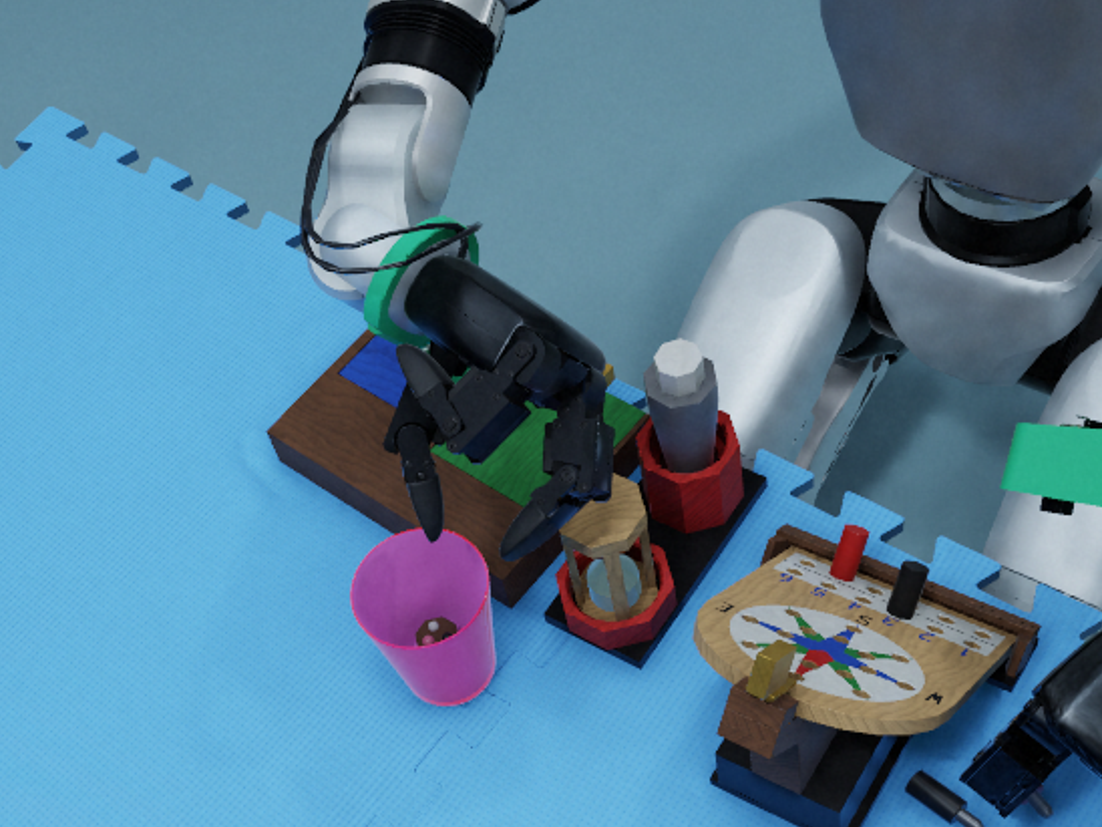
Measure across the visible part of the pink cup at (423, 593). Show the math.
Real size ~ 9.8 cm
Opposite edges: (382, 541), (490, 678)
Size in the image = sqrt((490 - 382)**2 + (678 - 541)**2) = 174 px
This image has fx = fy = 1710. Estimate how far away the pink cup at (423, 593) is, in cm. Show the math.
Depth = focal length * real size / size in the image = 1710 * 9.8 / 174 = 96.3 cm
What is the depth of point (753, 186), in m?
1.59
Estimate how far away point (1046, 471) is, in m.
0.75
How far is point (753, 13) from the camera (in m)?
1.71
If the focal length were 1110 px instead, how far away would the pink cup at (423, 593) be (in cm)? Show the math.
Depth = focal length * real size / size in the image = 1110 * 9.8 / 174 = 62.5 cm
